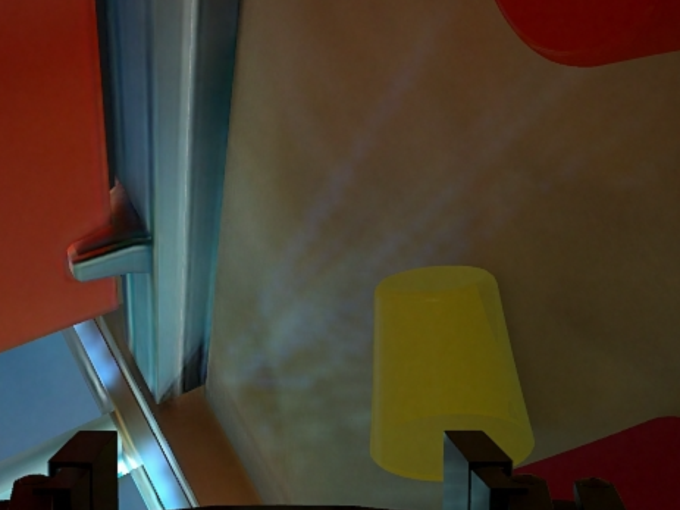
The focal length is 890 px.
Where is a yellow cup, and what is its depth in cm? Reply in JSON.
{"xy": [439, 385], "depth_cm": 37.8}
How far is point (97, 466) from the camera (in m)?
0.149
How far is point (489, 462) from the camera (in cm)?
14.5
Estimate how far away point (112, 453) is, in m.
0.161
